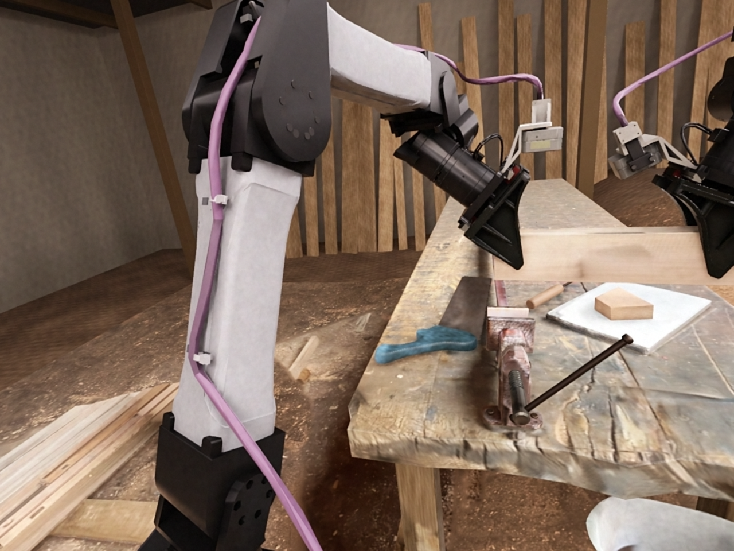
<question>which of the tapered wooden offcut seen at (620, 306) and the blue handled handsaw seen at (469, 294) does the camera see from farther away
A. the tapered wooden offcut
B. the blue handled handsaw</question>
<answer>B.</answer>
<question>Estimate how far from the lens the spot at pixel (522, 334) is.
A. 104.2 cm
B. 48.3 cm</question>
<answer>B.</answer>
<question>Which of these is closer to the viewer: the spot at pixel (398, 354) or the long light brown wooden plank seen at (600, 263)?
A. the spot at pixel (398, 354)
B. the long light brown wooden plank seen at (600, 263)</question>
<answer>B.</answer>
